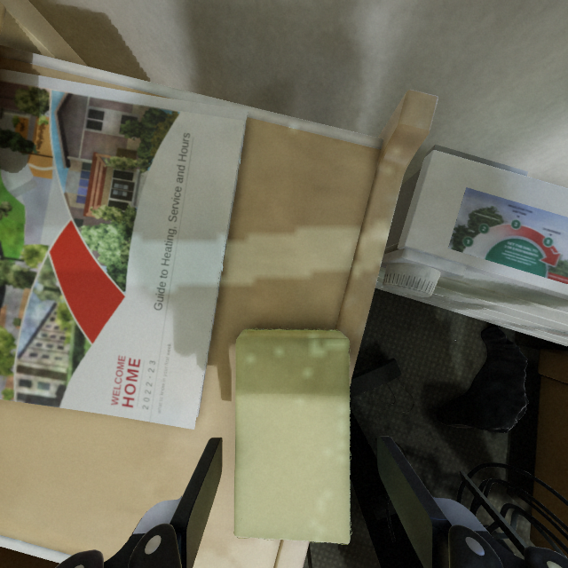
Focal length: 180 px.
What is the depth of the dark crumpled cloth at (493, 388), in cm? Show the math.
Physical size ≈ 40.0 cm
Opposite edges: (472, 427), (517, 346)
Size in pixels = √((517 − 472)² + (427 − 346)²) = 93 px
Depth = focal length × physical size / size in pixels = 180 × 40.0 / 93 = 77.4 cm
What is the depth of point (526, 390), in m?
0.780
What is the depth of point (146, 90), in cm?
12.7
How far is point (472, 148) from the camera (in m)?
0.206
